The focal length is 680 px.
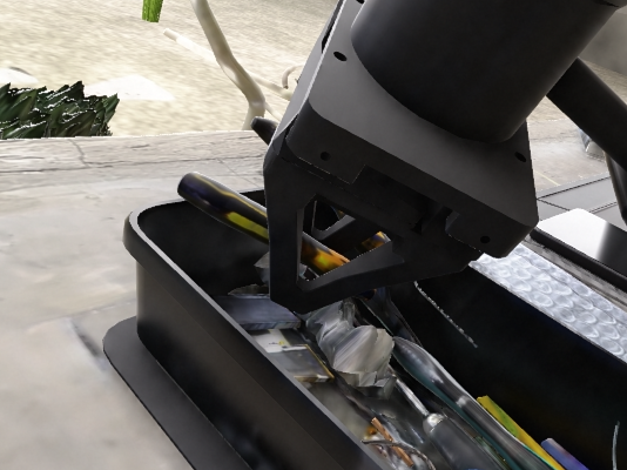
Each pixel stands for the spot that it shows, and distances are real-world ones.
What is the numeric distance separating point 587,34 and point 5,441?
193 mm

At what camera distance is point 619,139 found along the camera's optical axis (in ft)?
0.620

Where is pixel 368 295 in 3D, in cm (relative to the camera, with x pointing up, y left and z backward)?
(-2.3, -2.0, -25.2)

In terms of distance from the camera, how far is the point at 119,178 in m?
0.364

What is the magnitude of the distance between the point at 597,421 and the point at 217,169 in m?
0.256

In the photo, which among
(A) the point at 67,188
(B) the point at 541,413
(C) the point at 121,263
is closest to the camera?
(B) the point at 541,413

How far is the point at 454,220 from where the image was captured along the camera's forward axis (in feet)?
0.540

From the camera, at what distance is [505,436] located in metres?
0.213

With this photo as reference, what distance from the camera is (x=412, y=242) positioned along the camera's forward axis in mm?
192

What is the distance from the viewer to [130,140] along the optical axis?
1.351 feet

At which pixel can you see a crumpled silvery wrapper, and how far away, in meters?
(362, 361), 0.240 meters

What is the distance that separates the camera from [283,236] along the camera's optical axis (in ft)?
0.705

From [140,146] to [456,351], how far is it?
0.236 meters

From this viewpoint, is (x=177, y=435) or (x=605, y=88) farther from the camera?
(x=177, y=435)

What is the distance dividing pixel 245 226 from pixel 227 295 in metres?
0.040

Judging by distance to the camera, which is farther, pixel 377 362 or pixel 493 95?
pixel 377 362

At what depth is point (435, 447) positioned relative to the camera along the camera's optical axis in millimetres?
222

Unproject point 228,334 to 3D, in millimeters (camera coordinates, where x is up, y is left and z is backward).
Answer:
(-27, 23, -190)
